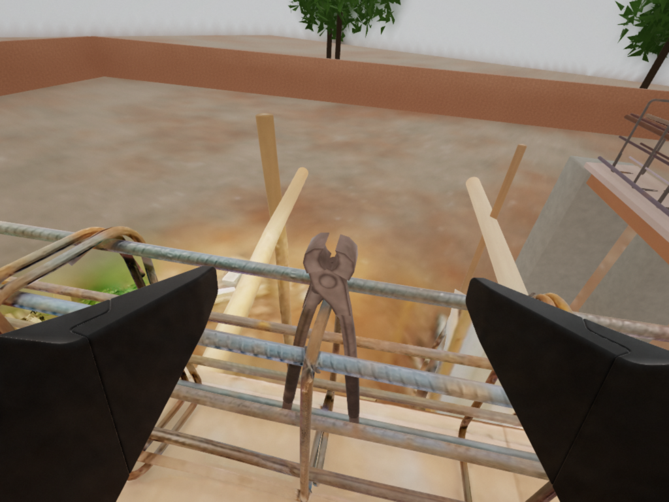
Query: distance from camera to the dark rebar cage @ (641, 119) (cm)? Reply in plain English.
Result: From the viewpoint of this photo, the dark rebar cage @ (641, 119) is 108.8 cm away.
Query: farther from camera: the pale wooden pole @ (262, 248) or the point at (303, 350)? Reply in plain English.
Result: Looking at the pale wooden pole @ (262, 248) and the point at (303, 350), the one further back is the pale wooden pole @ (262, 248).
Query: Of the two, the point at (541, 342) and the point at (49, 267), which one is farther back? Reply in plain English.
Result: Comparing the point at (541, 342) with the point at (49, 267), the object at greater depth is the point at (49, 267).
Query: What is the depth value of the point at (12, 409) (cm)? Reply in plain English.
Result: From the lens, the point at (12, 409) is about 4.5 cm away.
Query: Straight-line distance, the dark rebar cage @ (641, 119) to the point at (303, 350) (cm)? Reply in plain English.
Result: The vector from the dark rebar cage @ (641, 119) to the point at (303, 350) has a length of 148.3 cm.
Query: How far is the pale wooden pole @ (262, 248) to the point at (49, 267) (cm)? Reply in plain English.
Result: Measured point to point, the pale wooden pole @ (262, 248) and the point at (49, 267) are 81.3 cm apart.
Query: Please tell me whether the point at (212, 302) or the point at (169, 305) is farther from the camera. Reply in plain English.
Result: Comparing the point at (169, 305) and the point at (212, 302), the more distant object is the point at (212, 302).
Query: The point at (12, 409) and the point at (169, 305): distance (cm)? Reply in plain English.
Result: The distance separating the point at (12, 409) and the point at (169, 305) is roughly 3.6 cm.
